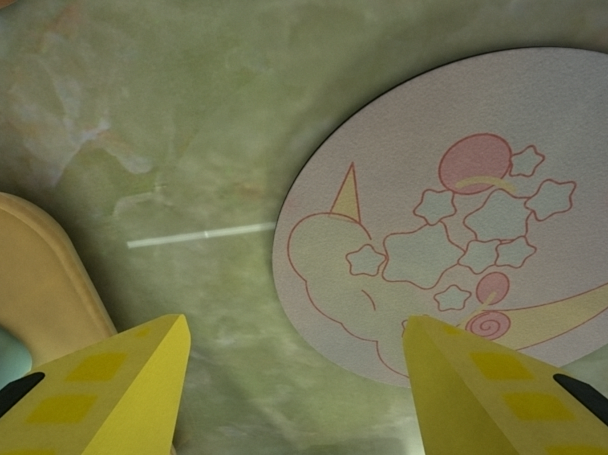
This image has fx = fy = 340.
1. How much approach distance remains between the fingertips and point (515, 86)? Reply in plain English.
Along the gripper's pointing direction, point (515, 86) lies ahead of the fingertips by 5.2 cm.
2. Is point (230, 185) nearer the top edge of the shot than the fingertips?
Yes.
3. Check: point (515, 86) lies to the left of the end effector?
no
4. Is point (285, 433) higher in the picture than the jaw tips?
No.
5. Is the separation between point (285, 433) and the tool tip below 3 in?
no
